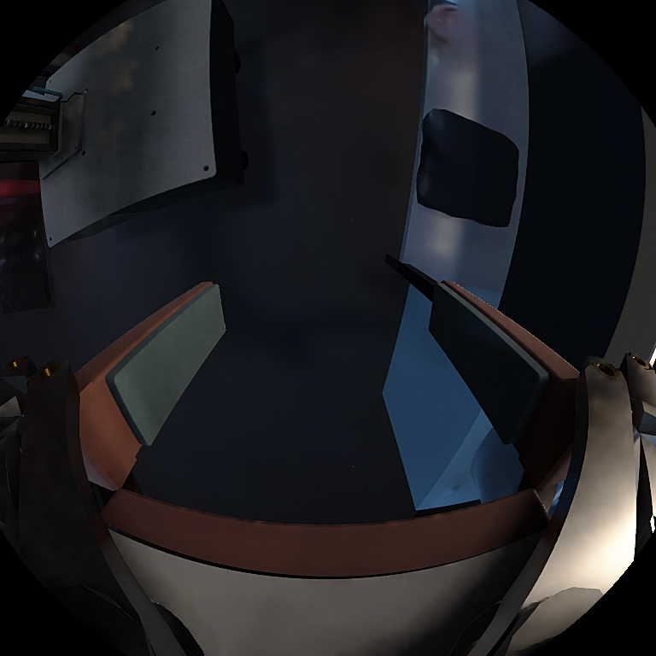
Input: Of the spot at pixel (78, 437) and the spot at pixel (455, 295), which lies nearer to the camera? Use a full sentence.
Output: Between the spot at pixel (78, 437) and the spot at pixel (455, 295), the one more in the foreground is the spot at pixel (78, 437).
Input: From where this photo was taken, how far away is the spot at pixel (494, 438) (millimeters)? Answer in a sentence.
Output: The camera's distance to the spot at pixel (494, 438) comes out to 444 millimetres.
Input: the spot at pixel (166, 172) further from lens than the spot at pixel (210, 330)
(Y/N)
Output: Y
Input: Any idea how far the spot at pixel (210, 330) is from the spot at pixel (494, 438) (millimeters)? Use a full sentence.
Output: The segment joining the spot at pixel (210, 330) and the spot at pixel (494, 438) has a length of 576 millimetres.
